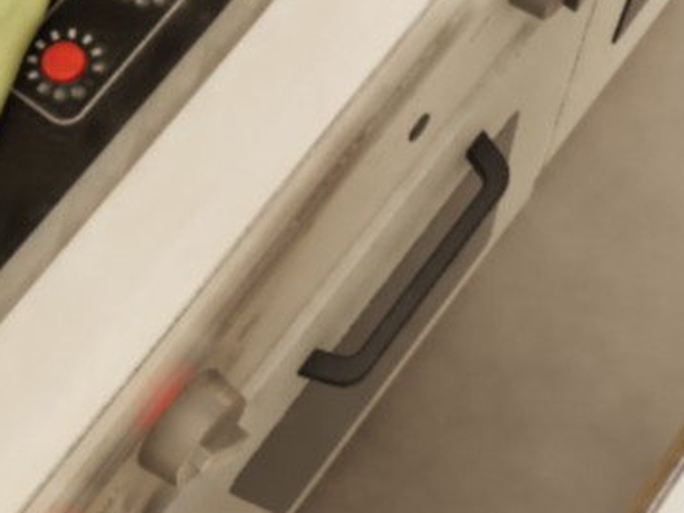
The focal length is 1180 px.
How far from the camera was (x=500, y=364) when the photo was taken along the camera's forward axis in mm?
852

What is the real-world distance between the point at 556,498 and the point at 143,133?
1.860 ft

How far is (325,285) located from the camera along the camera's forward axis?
42.4 cm

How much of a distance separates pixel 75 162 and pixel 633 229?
60.9 cm

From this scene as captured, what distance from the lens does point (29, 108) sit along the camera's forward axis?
13.45 inches

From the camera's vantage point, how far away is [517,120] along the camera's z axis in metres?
0.54

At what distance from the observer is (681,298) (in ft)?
2.81

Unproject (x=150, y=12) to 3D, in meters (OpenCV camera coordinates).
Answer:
(-0.056, -0.071, 0.348)

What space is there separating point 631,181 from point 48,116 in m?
0.62

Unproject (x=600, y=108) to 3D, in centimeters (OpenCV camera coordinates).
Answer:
(19.8, -11.3, 89.8)

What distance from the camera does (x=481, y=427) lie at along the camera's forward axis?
841mm

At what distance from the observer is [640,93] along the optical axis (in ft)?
2.95

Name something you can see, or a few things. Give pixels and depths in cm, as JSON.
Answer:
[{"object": "oven door", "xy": [277, 415], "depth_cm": 47.8}]

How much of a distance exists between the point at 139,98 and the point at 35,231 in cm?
4.8

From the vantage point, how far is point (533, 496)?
0.83 metres
